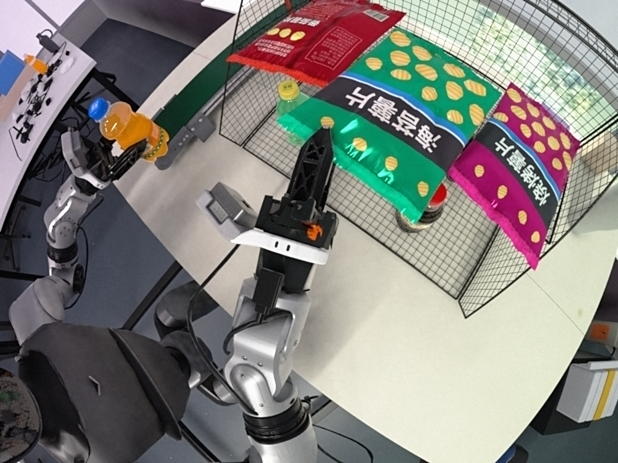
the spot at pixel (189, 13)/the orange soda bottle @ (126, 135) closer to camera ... The orange soda bottle @ (126, 135)
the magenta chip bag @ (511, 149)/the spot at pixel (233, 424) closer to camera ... The magenta chip bag @ (511, 149)
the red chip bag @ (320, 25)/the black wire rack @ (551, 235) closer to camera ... The black wire rack
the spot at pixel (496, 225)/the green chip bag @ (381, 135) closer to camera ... The green chip bag @ (381, 135)
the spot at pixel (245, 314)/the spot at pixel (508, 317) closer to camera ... The spot at pixel (245, 314)
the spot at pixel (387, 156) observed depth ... 233 millimetres
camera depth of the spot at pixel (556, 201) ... 222 millimetres
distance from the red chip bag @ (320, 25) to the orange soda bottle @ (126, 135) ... 302 millimetres
